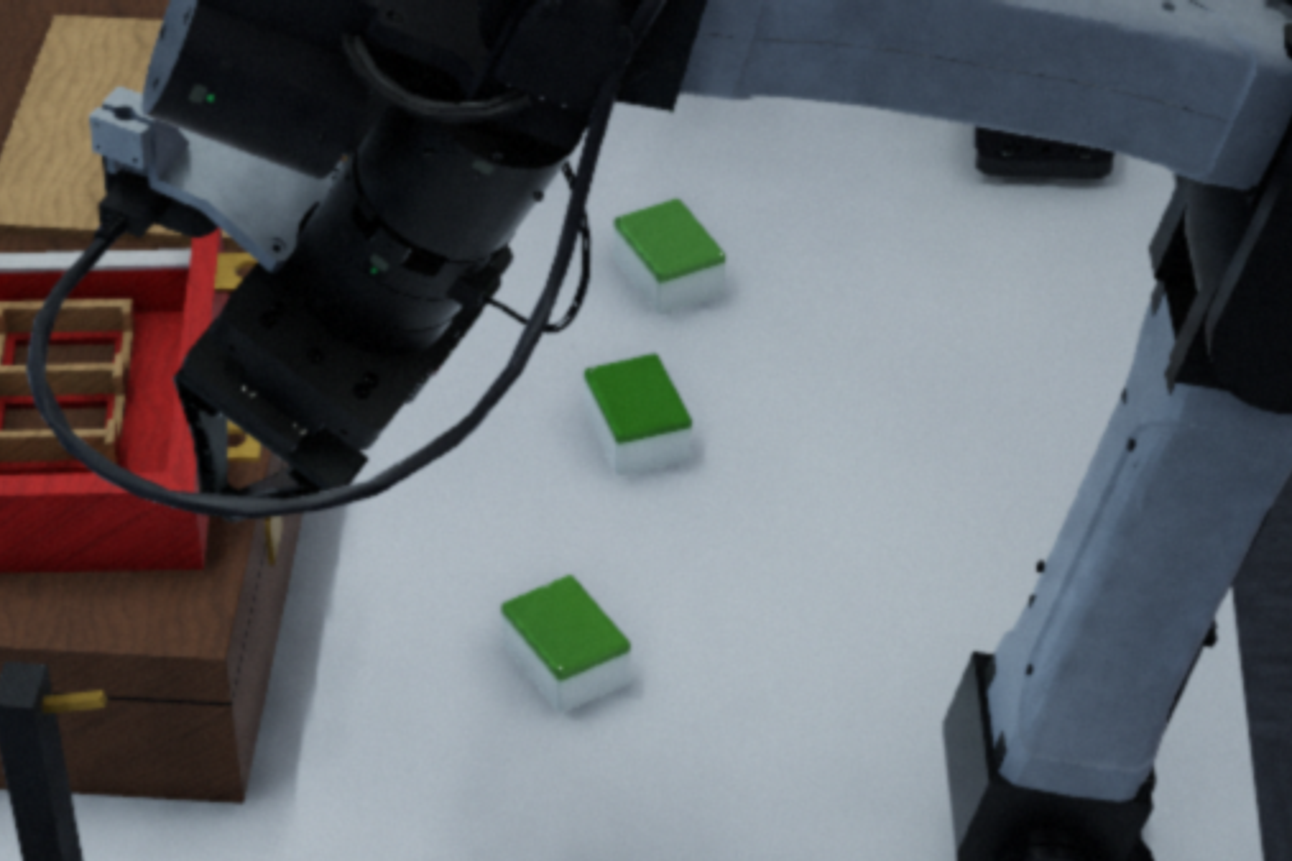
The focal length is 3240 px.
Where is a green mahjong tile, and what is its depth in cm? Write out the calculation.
Pixel: (675, 269)
Edge pixels: (626, 270), (714, 241)
Size in pixels = sqrt((714 - 626)^2 + (270 - 241)^2) = 93 px
Physical size: about 4.7 cm
Distance from the camera = focal length * physical size / size in pixels = 3240 * 4.7 / 93 = 163.7 cm
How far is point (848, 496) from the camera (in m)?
1.50
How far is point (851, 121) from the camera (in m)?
1.70
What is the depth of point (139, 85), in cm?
158.9
